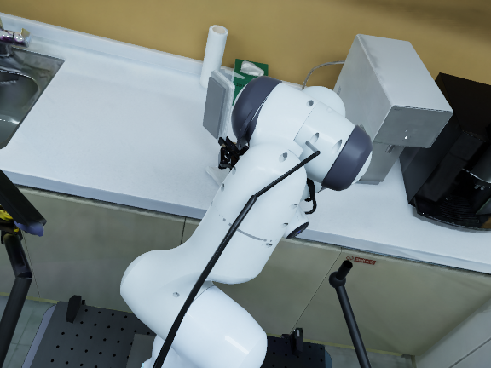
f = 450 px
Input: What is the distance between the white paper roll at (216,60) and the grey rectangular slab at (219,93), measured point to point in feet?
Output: 1.2
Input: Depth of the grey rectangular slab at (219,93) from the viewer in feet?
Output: 3.9
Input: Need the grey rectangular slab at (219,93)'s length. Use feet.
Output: 0.6
